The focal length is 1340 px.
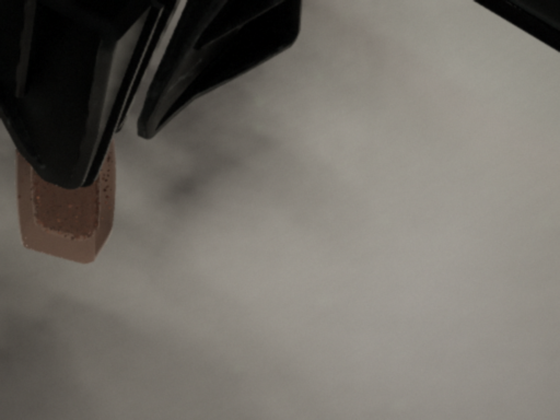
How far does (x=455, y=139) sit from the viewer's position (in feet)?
1.76

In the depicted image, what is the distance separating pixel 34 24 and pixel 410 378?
17.4 centimetres

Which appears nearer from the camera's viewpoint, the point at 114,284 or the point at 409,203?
the point at 114,284

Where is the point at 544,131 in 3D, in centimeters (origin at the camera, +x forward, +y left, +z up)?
(54.9, -10.8, 3.2)

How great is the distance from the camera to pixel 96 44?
0.35 m

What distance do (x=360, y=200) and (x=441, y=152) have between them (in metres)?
0.05

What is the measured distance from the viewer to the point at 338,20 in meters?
0.59

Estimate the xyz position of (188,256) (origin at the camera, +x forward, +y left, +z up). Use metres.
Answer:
(0.463, 0.031, -0.016)

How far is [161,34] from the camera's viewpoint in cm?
37.6

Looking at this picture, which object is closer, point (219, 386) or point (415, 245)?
point (219, 386)

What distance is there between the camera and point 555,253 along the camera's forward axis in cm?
49.1

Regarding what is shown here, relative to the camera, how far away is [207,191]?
1.609 ft

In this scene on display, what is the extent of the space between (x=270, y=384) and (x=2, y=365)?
83mm

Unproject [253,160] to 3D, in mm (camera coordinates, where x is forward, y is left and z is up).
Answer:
(508, 10, 19)

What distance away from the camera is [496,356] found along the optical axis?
1.464 ft

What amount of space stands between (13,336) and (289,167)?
134 millimetres

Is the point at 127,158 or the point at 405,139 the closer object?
the point at 127,158

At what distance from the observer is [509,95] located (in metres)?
0.57

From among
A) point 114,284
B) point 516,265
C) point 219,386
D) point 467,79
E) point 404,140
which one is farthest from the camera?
point 467,79

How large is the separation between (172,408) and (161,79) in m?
0.11

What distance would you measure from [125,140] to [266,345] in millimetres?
114

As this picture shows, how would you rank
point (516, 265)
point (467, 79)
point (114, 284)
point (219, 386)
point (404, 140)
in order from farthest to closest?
point (467, 79) > point (404, 140) > point (516, 265) > point (114, 284) > point (219, 386)

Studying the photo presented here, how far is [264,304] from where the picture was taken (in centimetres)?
45.0
